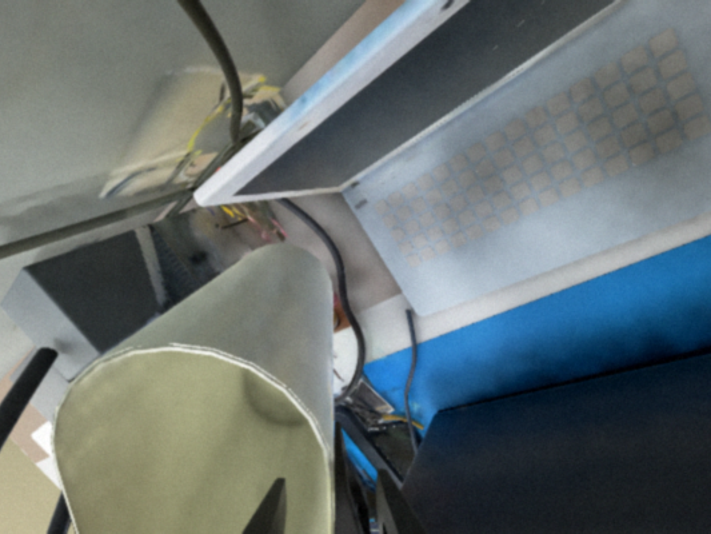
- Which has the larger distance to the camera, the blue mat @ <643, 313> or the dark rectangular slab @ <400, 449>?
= dark rectangular slab
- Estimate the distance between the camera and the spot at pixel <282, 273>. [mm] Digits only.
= 158
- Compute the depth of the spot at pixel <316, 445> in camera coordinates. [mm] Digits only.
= 231
